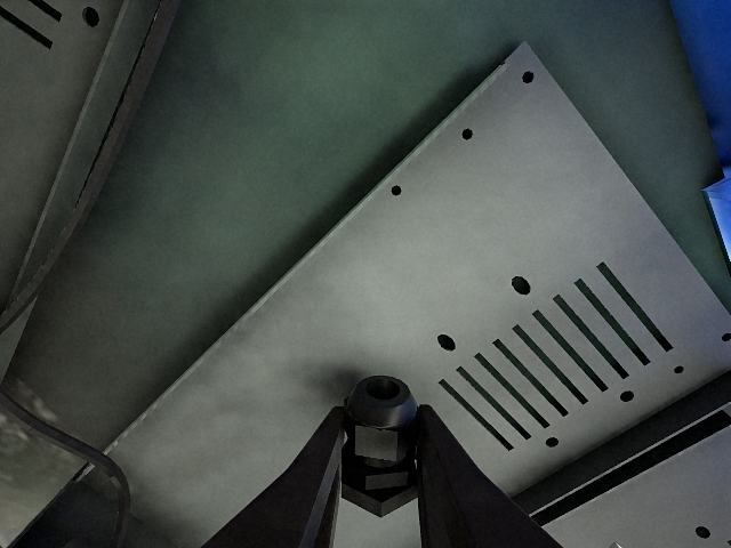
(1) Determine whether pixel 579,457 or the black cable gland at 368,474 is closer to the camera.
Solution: black cable gland at 368,474
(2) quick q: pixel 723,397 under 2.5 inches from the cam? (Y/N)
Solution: N
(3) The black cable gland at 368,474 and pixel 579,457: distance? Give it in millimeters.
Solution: 76
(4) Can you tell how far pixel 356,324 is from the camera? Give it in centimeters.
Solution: 11.3
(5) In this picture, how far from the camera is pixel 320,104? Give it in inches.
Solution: 3.9
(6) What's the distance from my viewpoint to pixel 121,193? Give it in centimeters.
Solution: 10.9
